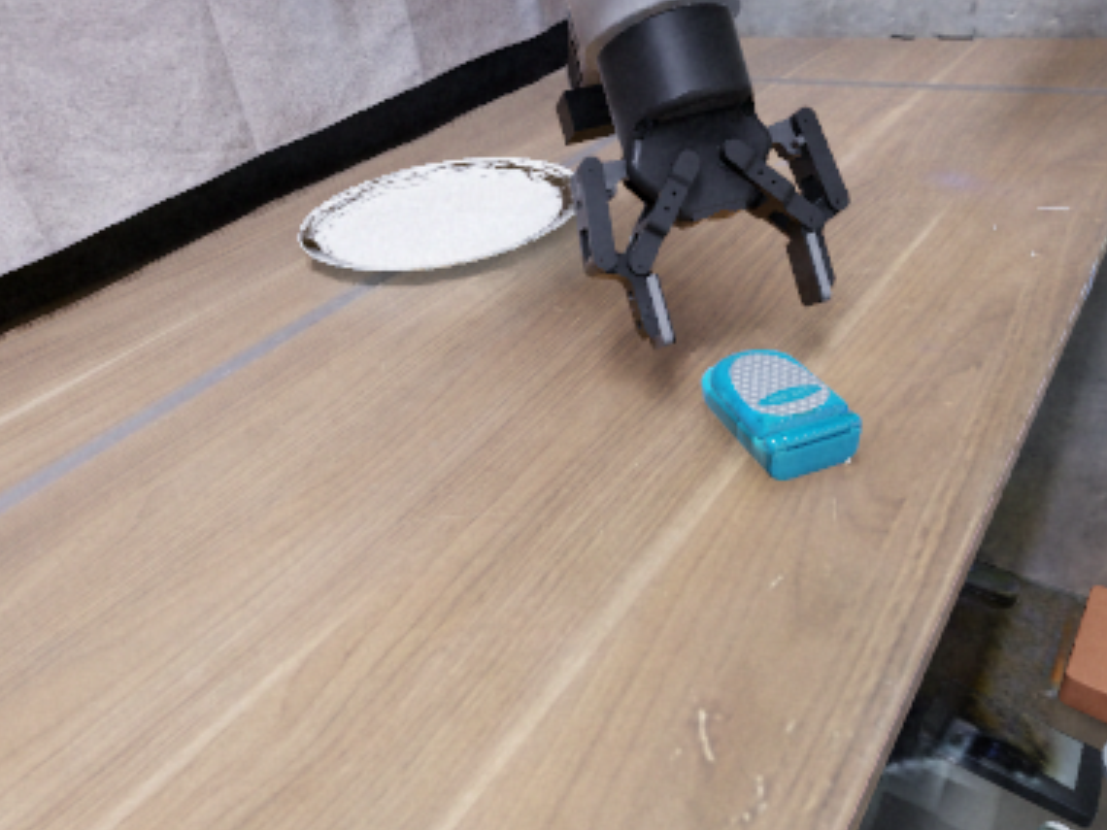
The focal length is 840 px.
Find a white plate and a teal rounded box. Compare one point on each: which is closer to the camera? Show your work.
White plate: pixel (388, 228), depth ≈ 77.0 cm
Teal rounded box: pixel (741, 394), depth ≈ 43.2 cm
Depths: 43.2 < 77.0
Closer: teal rounded box
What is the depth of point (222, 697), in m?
0.350
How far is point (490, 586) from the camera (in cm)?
38.3
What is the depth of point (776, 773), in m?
0.292
